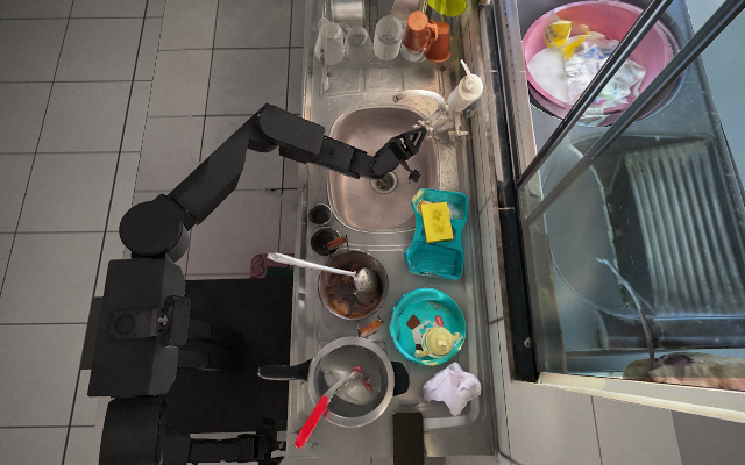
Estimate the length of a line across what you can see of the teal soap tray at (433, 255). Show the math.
Actual span: about 24.8 cm
Edges: (431, 276), (442, 190)
Span in pixels = sqrt((442 - 431)^2 + (276 - 190)^2) = 87 px
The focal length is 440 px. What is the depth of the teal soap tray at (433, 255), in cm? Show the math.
Distance from the camera = focal length * actual span / span in pixels = 440 * 24.8 / 87 = 125.4 cm
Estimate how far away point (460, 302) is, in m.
1.193
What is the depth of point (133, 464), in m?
0.805
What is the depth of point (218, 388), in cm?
174.9
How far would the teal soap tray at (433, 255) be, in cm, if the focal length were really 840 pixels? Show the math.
Distance from the camera = focal length * actual span / span in pixels = 840 * 24.8 / 87 = 239.4 cm
